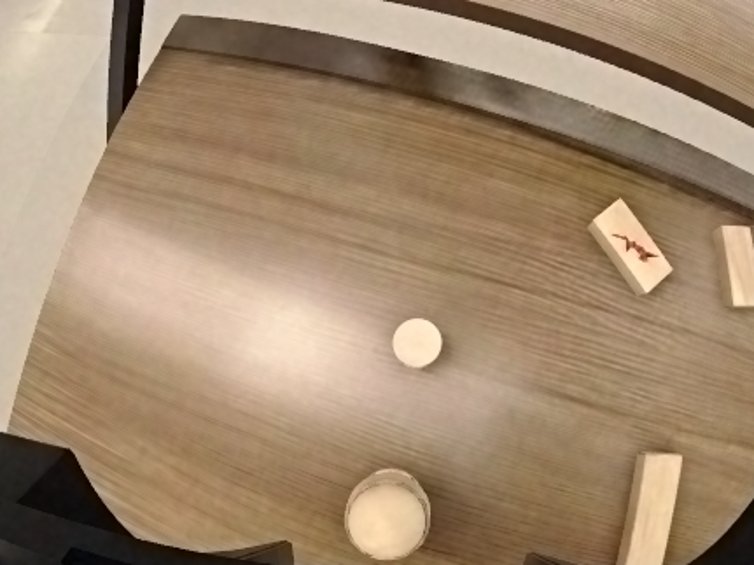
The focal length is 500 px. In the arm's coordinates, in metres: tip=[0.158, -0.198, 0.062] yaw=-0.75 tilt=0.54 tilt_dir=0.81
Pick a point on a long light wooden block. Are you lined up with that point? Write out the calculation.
Long light wooden block: pixel (648, 534)
Going straight down, the gripper lands at: (409, 490)
Error right in the picture ≈ 0.165 m
Error up in the picture ≈ -0.042 m
Picture right, in the arm's axes = (cos(yaw), sin(yaw)) = (cos(-0.75), sin(-0.75)) = (0.732, -0.682)
Picture up, in the arm's axes = (-sin(yaw), cos(yaw)) = (0.682, 0.732)
Move = error right · picture right + error up · picture up = 0.165 · (0.732, -0.682) + (-0.042) · (0.682, 0.732) = (0.092, -0.143) m
Target = tip + move = (0.158, -0.198) + (0.092, -0.143) = (0.250, -0.341) m
Length of the move = √(0.092² + (-0.143)²) = 0.170 m
Lined up (within 0.02 m)? 0.170 ≥ 0.02, so no
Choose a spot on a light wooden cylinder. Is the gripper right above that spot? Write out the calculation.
Light wooden cylinder: pixel (417, 350)
Going straight down, the gripper lands at: (409, 490)
Error right in the picture ≈ 0.001 m
Error up in the picture ≈ 0.078 m
Picture right, in the arm's axes = (cos(yaw), sin(yaw)) = (cos(-0.75), sin(-0.75)) = (0.732, -0.682)
Picture up, in the arm's axes = (-sin(yaw), cos(yaw)) = (0.682, 0.732)
Move = error right · picture right + error up · picture up = 0.001 · (0.732, -0.682) + 0.078 · (0.682, 0.732) = (0.054, 0.056) m
Target = tip + move = (0.158, -0.198) + (0.054, 0.056) = (0.212, -0.142) m
Length of the move = √(0.054² + 0.056²) = 0.078 m
Lined up (within 0.02 m)? 0.078 ≥ 0.02, so no
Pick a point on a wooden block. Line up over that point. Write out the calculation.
Wooden block: pixel (627, 235)
Going straight down, the gripper lands at: (409, 490)
Error right in the picture ≈ 0.144 m
Error up in the picture ≈ 0.163 m
Picture right, in the arm's axes = (cos(yaw), sin(yaw)) = (cos(-0.75), sin(-0.75)) = (0.732, -0.682)
Picture up, in the arm's axes = (-sin(yaw), cos(yaw)) = (0.682, 0.732)
Move = error right · picture right + error up · picture up = 0.144 · (0.732, -0.682) + 0.163 · (0.682, 0.732) = (0.217, 0.021) m
Target = tip + move = (0.158, -0.198) + (0.217, 0.021) = (0.375, -0.177) m
Length of the move = √(0.217² + 0.021²) = 0.218 m
Already lined up (within 0.02 m)? 0.218 ≥ 0.02, so no
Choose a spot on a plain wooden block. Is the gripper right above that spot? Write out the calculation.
Plain wooden block: pixel (746, 291)
Going straight down, the gripper lands at: (409, 490)
Error right in the picture ≈ 0.246 m
Error up in the picture ≈ 0.128 m
Picture right, in the arm's axes = (cos(yaw), sin(yaw)) = (cos(-0.75), sin(-0.75)) = (0.732, -0.682)
Picture up, in the arm's axes = (-sin(yaw), cos(yaw)) = (0.682, 0.732)
Move = error right · picture right + error up · picture up = 0.246 · (0.732, -0.682) + 0.128 · (0.682, 0.732) = (0.267, -0.074) m
Target = tip + move = (0.158, -0.198) + (0.267, -0.074) = (0.425, -0.272) m
Length of the move = √(0.267² + (-0.074)²) = 0.277 m
Lined up (within 0.02 m)? 0.277 ≥ 0.02, so no
